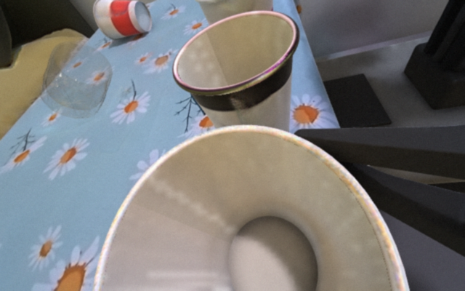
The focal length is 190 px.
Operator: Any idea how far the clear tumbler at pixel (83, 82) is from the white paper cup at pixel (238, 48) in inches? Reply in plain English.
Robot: approx 9.3 in
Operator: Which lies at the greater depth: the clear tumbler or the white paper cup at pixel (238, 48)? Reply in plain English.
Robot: That would be the clear tumbler.
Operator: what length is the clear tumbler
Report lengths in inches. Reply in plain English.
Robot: I make the clear tumbler about 4.3 in.
